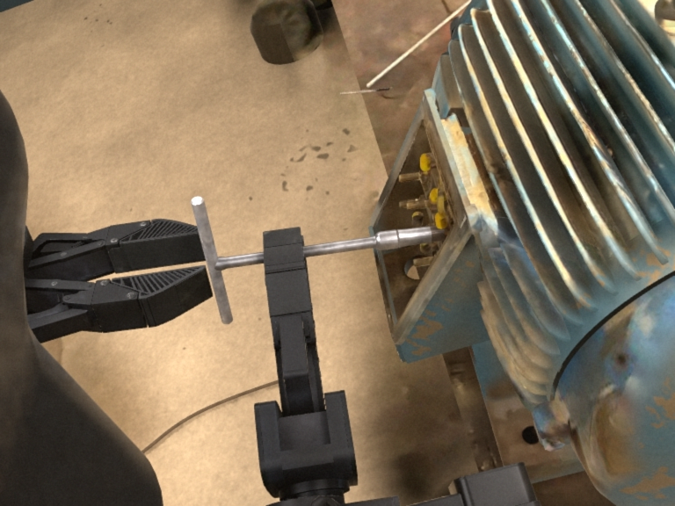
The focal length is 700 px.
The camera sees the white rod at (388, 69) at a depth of 96 centimeters.
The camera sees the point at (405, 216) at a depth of 59 centimeters.
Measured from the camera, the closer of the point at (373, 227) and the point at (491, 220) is the point at (491, 220).
